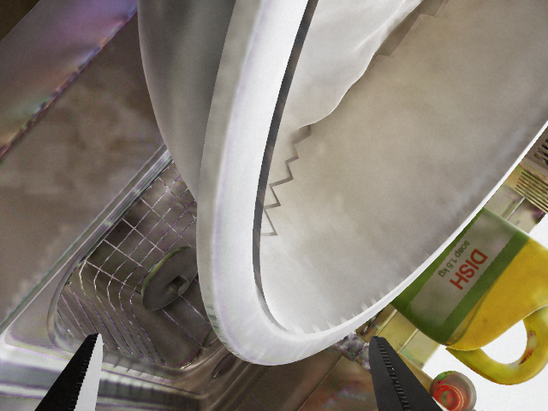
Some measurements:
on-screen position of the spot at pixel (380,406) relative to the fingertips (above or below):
below
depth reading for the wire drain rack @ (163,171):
13 inches
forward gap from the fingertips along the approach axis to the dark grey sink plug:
13 inches
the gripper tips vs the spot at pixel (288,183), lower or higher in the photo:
lower
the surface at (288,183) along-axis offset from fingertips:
8 inches
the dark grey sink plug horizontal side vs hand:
left
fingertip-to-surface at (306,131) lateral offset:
right 2 inches
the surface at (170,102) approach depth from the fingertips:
3 inches
